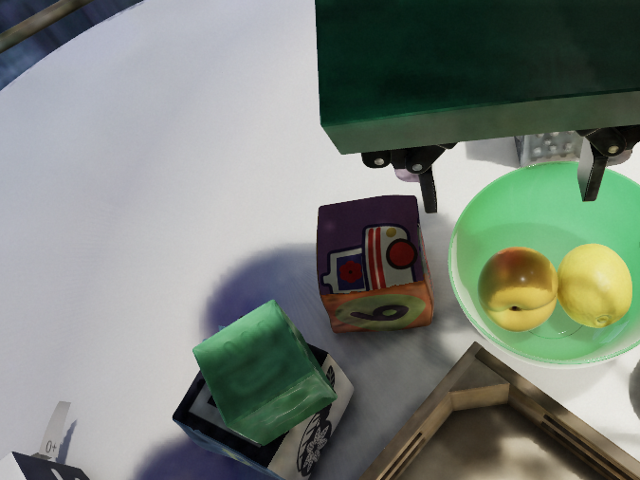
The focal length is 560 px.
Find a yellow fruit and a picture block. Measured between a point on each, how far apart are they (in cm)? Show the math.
Yellow fruit: pixel (601, 270), depth ≈ 38.5 cm
Picture block: pixel (358, 237), depth ≈ 39.3 cm
Offset across the image ≈ 17.0 cm
Depth offset = 39.3 − 38.5 = 0.8 cm
Distance = √(offset across the image² + depth offset²) = √(17.0² + 0.8²) = 17.0 cm
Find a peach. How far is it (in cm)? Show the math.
Position in the image: (528, 282)
Edges: (517, 246), (517, 332)
Span in pixels = 332 − 246 = 86 px
Actual span ≈ 6.3 cm
Distance from the camera = focal length × actual span / span in pixels = 560 × 6.3 / 86 = 41.0 cm
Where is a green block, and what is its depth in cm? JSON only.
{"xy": [254, 393], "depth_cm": 30.0}
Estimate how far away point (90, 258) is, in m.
0.527
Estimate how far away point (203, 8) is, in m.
0.689
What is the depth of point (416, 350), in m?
0.437
